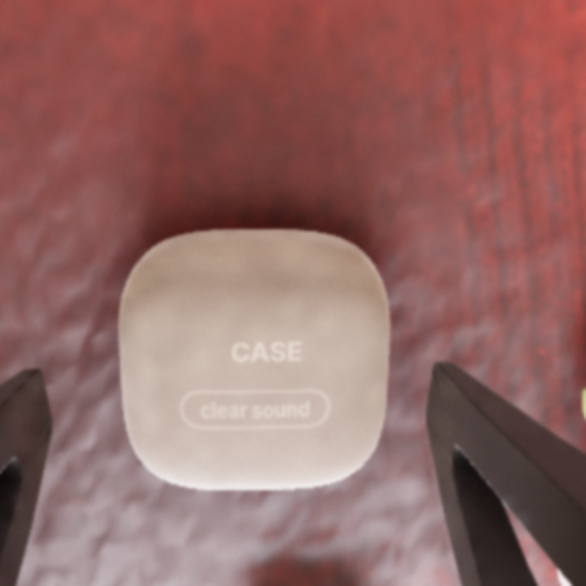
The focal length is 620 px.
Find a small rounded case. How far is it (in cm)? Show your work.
Pixel: (262, 369)
Edge pixels: (120, 359), (388, 359)
Apparent size = 388 - 120 = 268 px
True size: about 4.8 cm
Distance from the camera = focal length * true size / apparent size = 620 * 4.8 / 268 = 11.1 cm
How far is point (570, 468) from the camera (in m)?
0.071
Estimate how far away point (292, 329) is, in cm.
10.5
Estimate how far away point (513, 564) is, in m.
0.091
